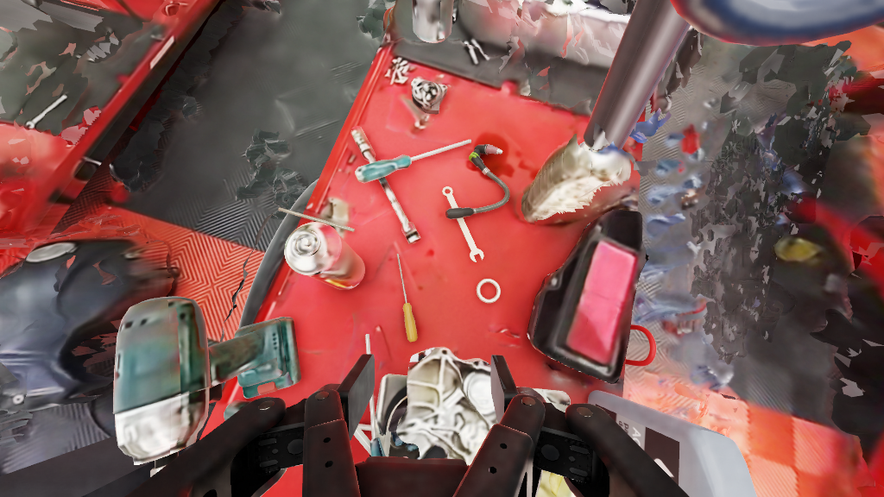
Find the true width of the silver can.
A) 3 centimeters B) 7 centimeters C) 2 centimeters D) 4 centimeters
B)
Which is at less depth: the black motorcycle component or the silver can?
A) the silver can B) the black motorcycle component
A)
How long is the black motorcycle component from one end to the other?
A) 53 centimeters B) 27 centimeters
B)
